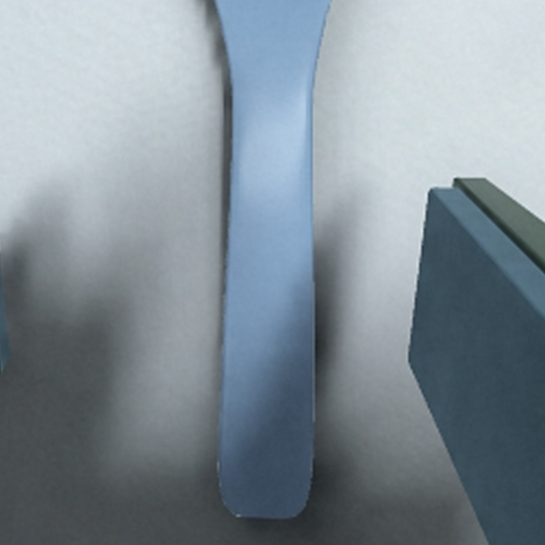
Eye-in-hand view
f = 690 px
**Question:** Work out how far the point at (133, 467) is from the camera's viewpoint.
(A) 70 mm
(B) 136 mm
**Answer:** B

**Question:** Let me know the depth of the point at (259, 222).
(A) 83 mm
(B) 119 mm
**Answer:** B

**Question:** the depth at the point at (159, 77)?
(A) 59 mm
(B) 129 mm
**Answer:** B

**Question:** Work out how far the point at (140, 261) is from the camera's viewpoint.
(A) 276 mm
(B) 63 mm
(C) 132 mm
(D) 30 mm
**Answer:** C

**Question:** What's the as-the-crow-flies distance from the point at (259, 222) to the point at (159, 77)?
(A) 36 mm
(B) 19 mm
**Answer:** A

